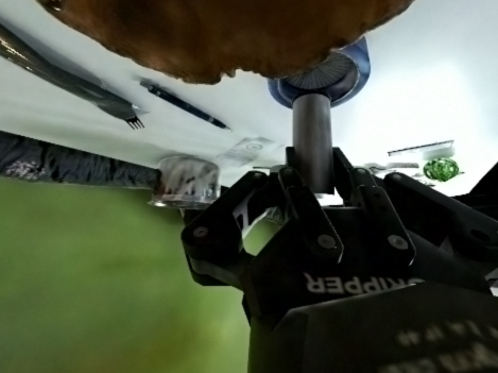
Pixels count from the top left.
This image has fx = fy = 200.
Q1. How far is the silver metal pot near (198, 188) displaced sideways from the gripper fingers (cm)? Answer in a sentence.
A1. Lining my fingers up with the silver metal pot near (198, 188) takes a sideways move of 19.8 cm to the left.

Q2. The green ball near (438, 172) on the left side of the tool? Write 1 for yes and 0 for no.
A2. 0

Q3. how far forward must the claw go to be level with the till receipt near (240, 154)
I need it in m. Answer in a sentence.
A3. Along the tool axis, the till receipt near (240, 154) sits beyond the tool tip by 0.267 m.

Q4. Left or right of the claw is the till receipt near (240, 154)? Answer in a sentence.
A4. In the photo, the till receipt near (240, 154) is found to the left of the gripper.

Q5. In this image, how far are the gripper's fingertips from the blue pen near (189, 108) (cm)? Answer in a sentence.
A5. The gap between the jaw tips and the blue pen near (189, 108) is about 19.7 cm.

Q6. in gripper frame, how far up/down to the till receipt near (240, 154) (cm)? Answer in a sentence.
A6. In gripper coordinates, the vertical correction needed to align with the till receipt near (240, 154) is 12.6 cm down.

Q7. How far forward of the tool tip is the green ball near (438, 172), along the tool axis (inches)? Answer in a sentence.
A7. The forward offset of the green ball near (438, 172) from the gripper's fingertips along the tool axis is 9.7 in.

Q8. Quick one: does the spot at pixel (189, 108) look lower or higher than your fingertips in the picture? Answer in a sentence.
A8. The spot at pixel (189, 108) is higher in the picture.

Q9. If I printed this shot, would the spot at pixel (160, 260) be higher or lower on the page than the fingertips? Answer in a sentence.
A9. The spot at pixel (160, 260) is lower in the shot.

